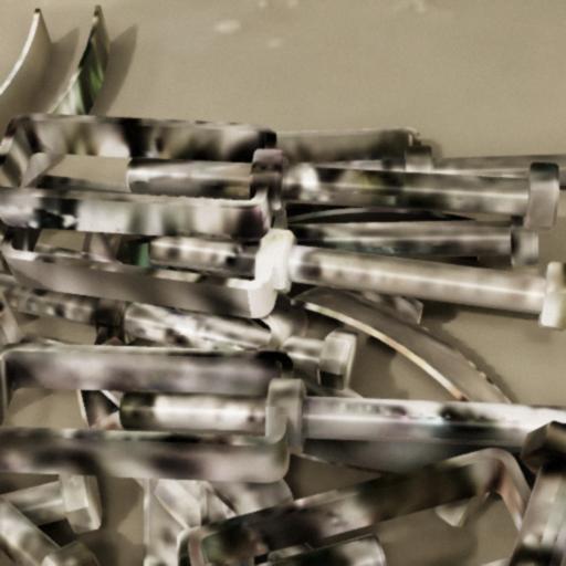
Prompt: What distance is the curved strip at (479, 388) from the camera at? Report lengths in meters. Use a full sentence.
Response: The distance between the lens and the curved strip at (479, 388) is 0.280 meters.

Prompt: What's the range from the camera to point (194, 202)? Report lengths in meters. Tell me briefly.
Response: Point (194, 202) is at a depth of 0.272 meters.

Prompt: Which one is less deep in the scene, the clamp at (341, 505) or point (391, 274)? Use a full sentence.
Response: The nearer to the camera, of the clamp at (341, 505) and point (391, 274), is the clamp at (341, 505).

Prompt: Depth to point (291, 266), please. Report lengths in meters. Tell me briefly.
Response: The distance between the lens and point (291, 266) is 0.281 meters.

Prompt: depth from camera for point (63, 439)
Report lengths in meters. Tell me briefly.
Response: Point (63, 439) has a depth from the camera of 0.241 meters.

